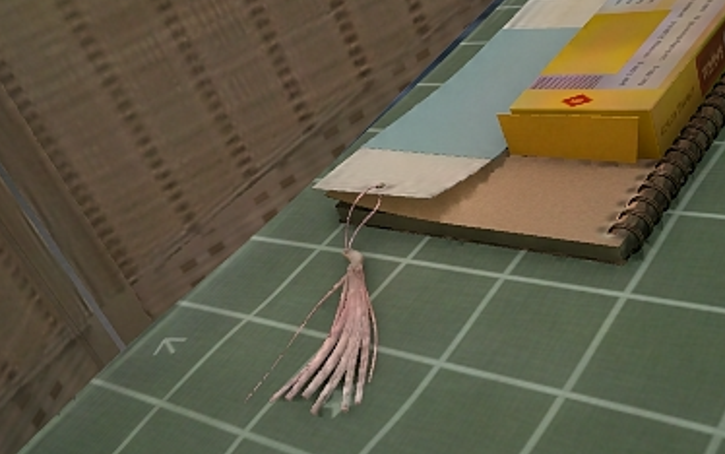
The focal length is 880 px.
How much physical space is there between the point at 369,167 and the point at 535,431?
6.85 inches

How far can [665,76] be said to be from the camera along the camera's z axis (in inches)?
13.55

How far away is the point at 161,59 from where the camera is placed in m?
0.613

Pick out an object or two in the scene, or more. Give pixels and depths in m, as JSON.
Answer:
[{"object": "brown spiral notebook", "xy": [598, 227], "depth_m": 0.322}, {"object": "yellow box", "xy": [638, 84], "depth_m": 0.347}]

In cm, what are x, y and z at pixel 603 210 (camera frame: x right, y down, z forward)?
(9.1, -0.6, 32.9)

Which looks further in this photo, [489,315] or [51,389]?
[51,389]

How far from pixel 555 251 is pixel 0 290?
386mm

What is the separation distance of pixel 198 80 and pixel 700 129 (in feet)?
1.260

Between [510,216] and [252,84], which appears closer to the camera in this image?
[510,216]

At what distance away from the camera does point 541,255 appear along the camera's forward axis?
0.337m

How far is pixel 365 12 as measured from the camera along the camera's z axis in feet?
2.193

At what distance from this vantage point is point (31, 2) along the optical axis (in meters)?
0.565

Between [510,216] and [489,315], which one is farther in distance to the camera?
[510,216]

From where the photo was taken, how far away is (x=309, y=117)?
2.219 feet

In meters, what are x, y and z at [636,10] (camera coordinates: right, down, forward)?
(0.127, -0.100, 0.403)

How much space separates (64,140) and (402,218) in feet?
1.026

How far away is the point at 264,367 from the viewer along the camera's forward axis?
34.6 centimetres

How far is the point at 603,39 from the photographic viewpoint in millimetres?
391
